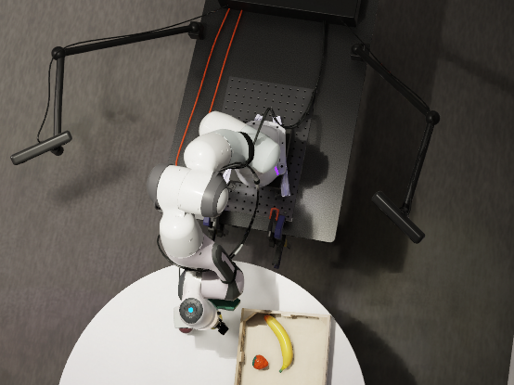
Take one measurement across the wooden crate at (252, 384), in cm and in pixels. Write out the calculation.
Real size ≈ 28.4 cm
Edge pixels: (236, 357), (327, 365)
Size in the image = √((327 - 236)² + (365 - 357)²) = 91 px
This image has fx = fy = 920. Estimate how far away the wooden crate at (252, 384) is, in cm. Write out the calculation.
Depth = focal length · real size / size in the image = 920 · 28.4 / 91 = 287.1 cm
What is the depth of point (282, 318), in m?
2.928
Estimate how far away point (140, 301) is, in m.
2.991
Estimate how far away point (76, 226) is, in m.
3.855
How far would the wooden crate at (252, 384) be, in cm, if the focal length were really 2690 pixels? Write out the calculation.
Depth = focal length · real size / size in the image = 2690 · 28.4 / 91 = 839.5 cm
